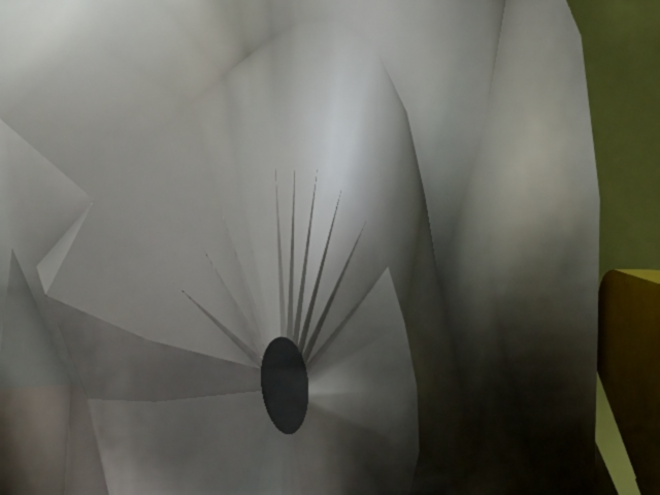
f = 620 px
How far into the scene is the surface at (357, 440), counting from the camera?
0.069 metres.

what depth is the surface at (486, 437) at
0.075 metres.

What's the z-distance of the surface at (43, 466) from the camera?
0.083 metres.

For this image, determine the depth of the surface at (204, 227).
0.075 metres.

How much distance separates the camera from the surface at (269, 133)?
0.081 metres.

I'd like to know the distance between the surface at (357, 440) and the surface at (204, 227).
0.031 metres.

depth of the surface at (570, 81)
0.080 metres.

